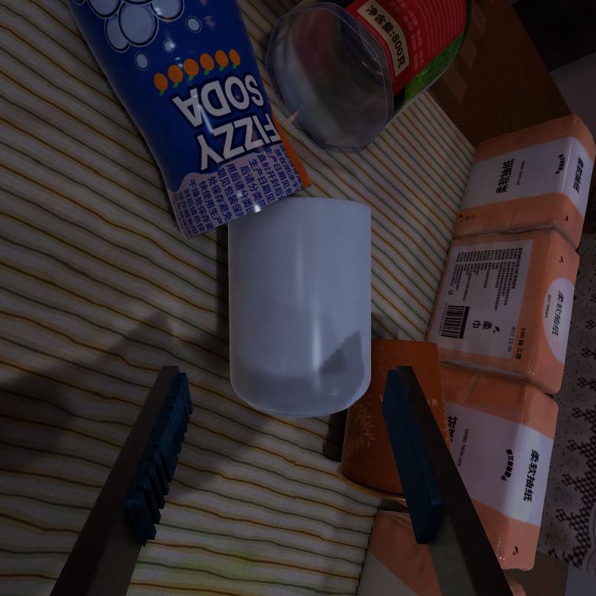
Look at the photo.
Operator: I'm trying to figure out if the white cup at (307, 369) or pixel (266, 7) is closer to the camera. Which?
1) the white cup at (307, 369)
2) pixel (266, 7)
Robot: 1
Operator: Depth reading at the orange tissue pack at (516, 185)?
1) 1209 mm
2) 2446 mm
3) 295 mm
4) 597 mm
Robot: 3
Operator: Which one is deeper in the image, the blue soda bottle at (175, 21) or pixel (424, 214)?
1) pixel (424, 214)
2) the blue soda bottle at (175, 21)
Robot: 1
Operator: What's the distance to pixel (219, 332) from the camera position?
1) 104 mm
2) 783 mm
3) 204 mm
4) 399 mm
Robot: 3
